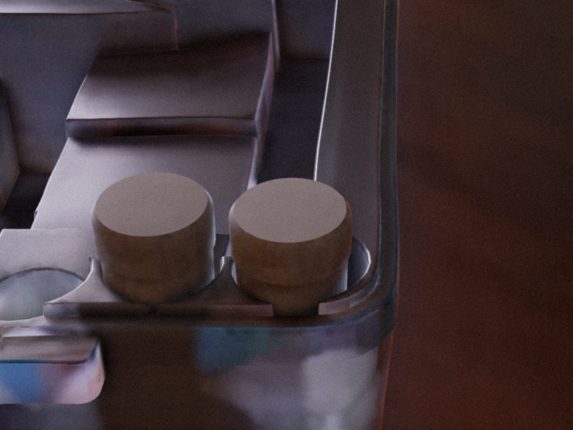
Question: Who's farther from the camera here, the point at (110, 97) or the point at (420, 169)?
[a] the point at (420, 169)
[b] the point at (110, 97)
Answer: a

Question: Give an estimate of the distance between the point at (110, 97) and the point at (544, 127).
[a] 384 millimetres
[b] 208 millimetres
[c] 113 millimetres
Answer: b

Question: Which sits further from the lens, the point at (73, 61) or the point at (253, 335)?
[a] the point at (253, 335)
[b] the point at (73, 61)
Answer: b

